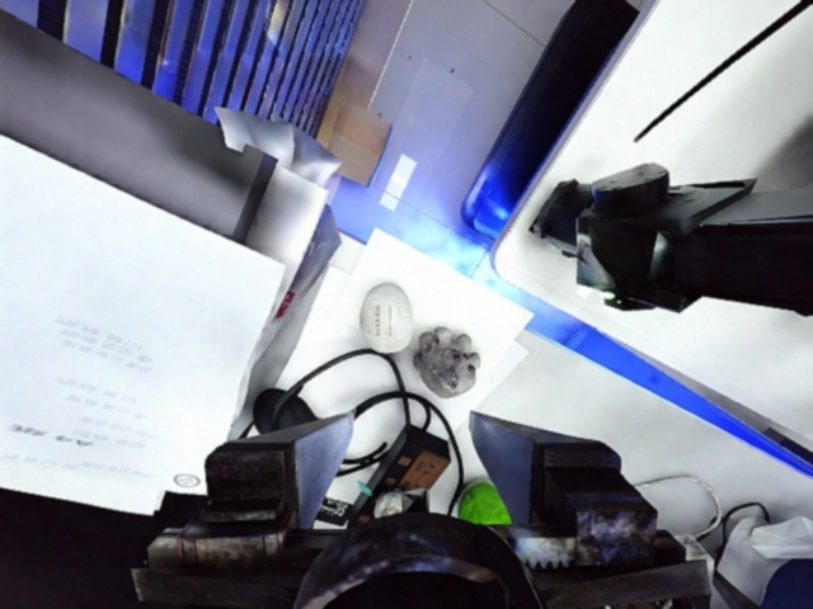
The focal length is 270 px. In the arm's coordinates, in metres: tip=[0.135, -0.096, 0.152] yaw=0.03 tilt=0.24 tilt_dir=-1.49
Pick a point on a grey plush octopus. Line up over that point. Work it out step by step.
Grey plush octopus: at (443, 362)
Where the gripper would land: (407, 337)
Error right in the picture: about 0.038 m
Error up in the picture: about -0.027 m
Picture right, in the arm's axes = (cos(yaw), sin(yaw)) = (cos(0.03), sin(0.03)) = (1.000, 0.030)
Picture up, in the arm's axes = (-sin(yaw), cos(yaw)) = (-0.030, 1.000)
Move = error right * picture right + error up * picture up = 0.038 * (1.000, 0.030) + (-0.027) * (-0.030, 1.000) = (0.039, -0.026) m
Goal = tip + move = (0.135, -0.096) + (0.039, -0.026) = (0.174, -0.122) m
Distance to move = sqrt(0.039^2 + (-0.026)^2) = 0.047 m
Lined up before moving (within 0.02 m)? 0.047 >= 0.02, so no
